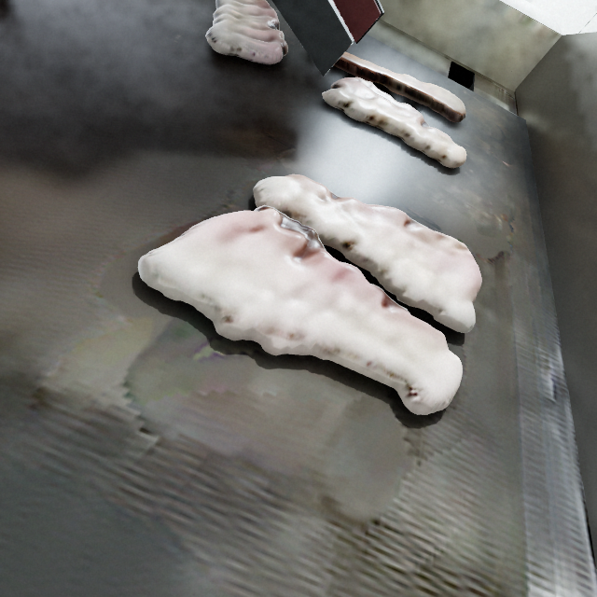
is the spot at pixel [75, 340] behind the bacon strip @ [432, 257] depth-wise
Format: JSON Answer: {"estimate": false}
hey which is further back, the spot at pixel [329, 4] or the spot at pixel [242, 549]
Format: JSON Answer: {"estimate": "spot at pixel [329, 4]"}
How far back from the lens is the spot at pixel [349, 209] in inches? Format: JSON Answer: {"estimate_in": 5.2}
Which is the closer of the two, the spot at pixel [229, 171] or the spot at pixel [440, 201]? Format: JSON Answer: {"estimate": "spot at pixel [229, 171]"}
